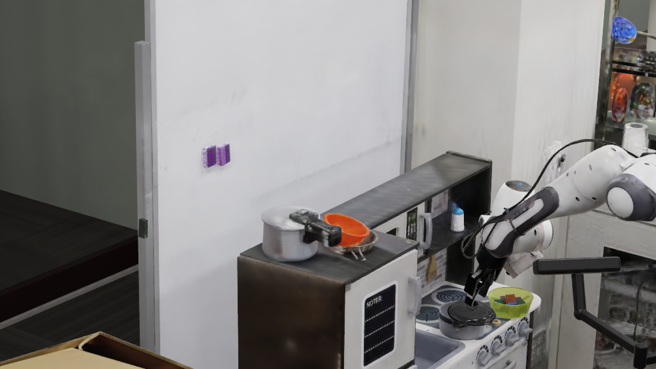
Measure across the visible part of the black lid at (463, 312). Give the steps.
Real size ≈ 12.2 cm
Edge pixels: (447, 311), (495, 314)
Size in pixels = √((495 − 447)² + (314 − 311)²) = 48 px
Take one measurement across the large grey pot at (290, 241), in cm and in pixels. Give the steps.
Real size ≈ 7.5 cm
Edge pixels: (298, 260), (303, 228)
Size in pixels = √((303 − 298)² + (260 − 228)²) = 32 px
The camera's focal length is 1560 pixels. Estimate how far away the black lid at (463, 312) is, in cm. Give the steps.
Depth = focal length × real size / size in pixels = 1560 × 12.2 / 48 = 396.5 cm
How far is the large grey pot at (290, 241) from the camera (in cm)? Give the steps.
Depth = focal length × real size / size in pixels = 1560 × 7.5 / 32 = 365.6 cm
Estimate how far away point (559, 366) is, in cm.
461.7
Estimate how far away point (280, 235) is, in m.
3.44
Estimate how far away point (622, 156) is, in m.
3.44
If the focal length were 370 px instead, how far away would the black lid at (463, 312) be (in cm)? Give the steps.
Depth = focal length × real size / size in pixels = 370 × 12.2 / 48 = 94.0 cm
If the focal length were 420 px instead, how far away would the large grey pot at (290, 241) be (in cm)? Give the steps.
Depth = focal length × real size / size in pixels = 420 × 7.5 / 32 = 98.4 cm
